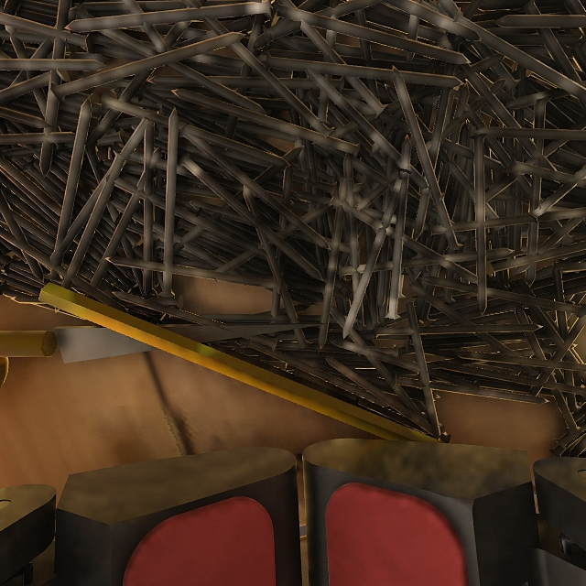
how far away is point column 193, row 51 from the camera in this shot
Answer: Point column 193, row 51 has a depth from the camera of 3.3 inches.
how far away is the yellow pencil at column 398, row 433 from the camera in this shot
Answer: From the lens, the yellow pencil at column 398, row 433 is about 4.1 inches away.
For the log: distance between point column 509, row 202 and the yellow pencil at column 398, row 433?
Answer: The Euclidean distance from point column 509, row 202 to the yellow pencil at column 398, row 433 measures 2.9 inches.
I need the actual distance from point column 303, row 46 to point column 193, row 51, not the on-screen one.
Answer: The direct distance between point column 303, row 46 and point column 193, row 51 works out to 1.1 inches.
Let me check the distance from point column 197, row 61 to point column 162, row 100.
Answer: Point column 162, row 100 lies at a distance from point column 197, row 61 of about 0.5 inches.
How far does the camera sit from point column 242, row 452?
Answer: Along the camera's viewing axis, point column 242, row 452 is 3.9 inches out.
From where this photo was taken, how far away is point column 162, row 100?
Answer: Measured from the camera, point column 162, row 100 is 3.5 inches away.
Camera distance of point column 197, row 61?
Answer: Point column 197, row 61 sits 3.4 inches from the camera.
